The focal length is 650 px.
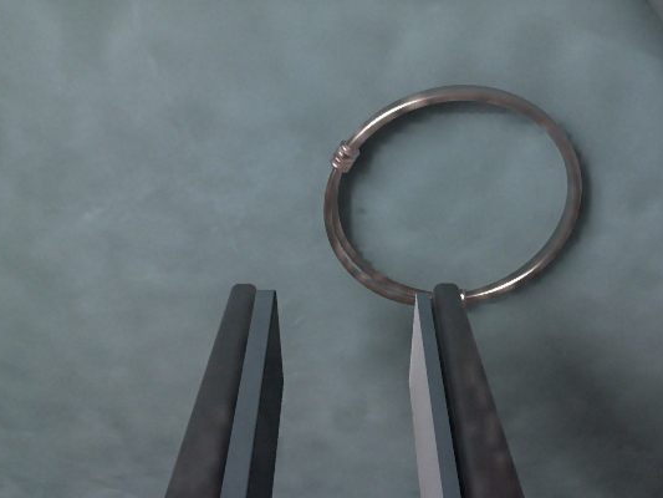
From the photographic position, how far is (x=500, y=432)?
3.10 inches

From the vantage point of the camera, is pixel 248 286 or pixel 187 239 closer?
pixel 248 286

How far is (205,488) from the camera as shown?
0.240 ft

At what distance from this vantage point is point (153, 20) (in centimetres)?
10.6

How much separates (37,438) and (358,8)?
0.134 m

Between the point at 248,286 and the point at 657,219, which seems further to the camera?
the point at 657,219

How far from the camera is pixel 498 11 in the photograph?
0.342ft

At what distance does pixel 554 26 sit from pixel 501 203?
0.111 feet

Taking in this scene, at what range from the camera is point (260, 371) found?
8.8 centimetres

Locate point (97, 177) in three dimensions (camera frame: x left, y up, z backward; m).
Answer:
(0.044, 0.013, -0.124)

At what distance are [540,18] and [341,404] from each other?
9.8cm

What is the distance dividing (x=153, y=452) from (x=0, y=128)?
0.304ft

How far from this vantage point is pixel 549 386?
15.5 centimetres

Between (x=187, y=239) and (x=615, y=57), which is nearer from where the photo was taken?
(x=615, y=57)

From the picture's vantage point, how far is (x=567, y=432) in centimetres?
16.5

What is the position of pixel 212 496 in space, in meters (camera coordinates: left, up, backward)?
(0.013, -0.027, -0.073)

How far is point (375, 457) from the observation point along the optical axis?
17.2 centimetres
